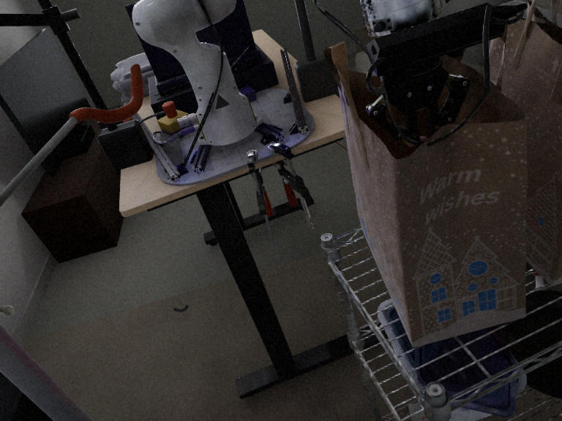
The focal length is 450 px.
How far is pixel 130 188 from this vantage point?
122.9 centimetres

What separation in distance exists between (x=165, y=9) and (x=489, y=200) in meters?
0.792

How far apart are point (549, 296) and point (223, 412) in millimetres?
1295

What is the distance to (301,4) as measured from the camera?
1.231m

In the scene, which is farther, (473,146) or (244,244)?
(244,244)

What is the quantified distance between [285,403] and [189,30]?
138.9 cm

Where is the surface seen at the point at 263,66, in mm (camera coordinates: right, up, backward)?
(-59, 473, -1479)

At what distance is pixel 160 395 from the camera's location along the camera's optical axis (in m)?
1.926

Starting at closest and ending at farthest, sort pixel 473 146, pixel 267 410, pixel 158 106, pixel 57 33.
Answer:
1. pixel 473 146
2. pixel 57 33
3. pixel 158 106
4. pixel 267 410

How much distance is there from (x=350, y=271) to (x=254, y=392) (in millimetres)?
756

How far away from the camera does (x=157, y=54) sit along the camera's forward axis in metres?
1.405

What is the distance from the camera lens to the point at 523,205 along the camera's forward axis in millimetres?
546

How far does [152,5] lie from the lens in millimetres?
979

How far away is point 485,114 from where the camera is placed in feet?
1.929

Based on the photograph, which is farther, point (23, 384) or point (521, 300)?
point (521, 300)

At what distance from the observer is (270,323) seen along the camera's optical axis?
62.19 inches

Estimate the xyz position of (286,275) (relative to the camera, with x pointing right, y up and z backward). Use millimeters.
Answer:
(28, -334, -2293)
